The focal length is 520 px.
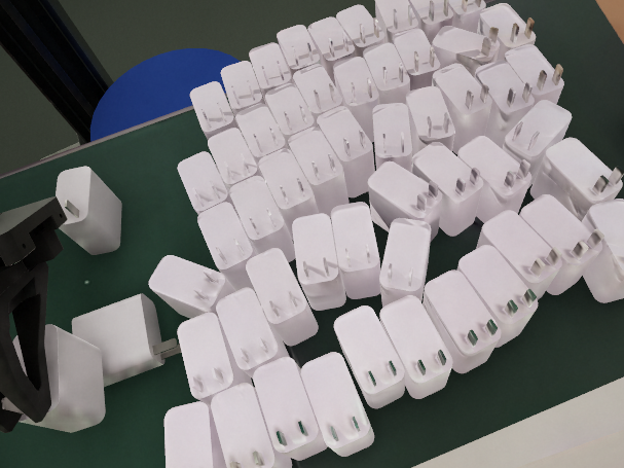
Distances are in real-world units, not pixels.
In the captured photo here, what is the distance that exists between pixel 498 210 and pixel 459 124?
76 millimetres

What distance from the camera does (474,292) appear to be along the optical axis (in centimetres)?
31.3

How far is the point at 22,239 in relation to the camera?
22.6 cm

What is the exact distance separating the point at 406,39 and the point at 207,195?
208 mm

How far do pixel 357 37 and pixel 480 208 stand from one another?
0.18m

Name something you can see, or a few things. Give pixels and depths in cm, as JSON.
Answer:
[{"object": "white casing", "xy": [325, 293], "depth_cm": 35.0}]

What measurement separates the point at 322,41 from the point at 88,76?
641mm

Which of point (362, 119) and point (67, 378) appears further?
point (362, 119)

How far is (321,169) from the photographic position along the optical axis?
372mm

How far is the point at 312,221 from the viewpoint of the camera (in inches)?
13.92

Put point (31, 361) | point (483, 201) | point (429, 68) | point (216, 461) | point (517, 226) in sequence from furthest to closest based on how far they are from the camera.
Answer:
point (429, 68) → point (483, 201) → point (517, 226) → point (216, 461) → point (31, 361)

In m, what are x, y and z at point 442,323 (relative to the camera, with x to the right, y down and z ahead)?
(0.079, 0.054, 0.312)

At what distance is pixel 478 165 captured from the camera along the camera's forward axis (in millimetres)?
354

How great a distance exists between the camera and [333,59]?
0.42 meters

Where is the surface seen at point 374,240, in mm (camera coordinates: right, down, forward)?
(42, 4, 340)

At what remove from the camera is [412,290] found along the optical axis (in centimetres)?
32.0

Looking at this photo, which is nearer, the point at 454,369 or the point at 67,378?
the point at 67,378

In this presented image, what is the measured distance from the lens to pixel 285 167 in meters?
0.38
